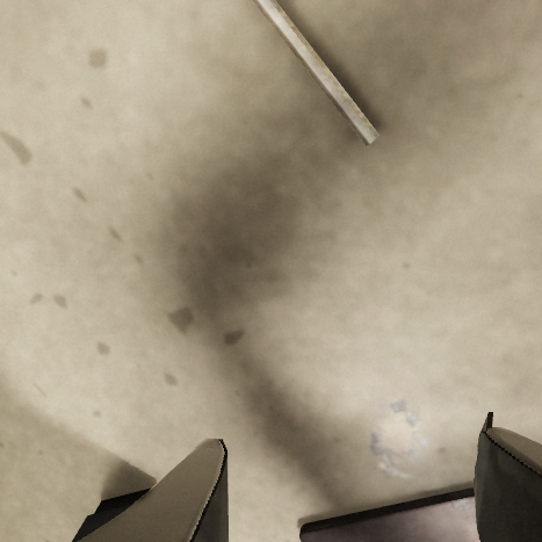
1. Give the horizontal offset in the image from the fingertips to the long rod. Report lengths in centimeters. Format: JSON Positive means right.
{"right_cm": -0.3}
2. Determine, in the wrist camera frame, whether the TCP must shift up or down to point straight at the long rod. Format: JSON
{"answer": "up"}
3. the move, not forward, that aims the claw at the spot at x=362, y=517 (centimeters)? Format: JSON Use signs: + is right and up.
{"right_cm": 3.7, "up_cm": -19.3}
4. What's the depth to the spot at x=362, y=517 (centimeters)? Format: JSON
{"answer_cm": 36.9}
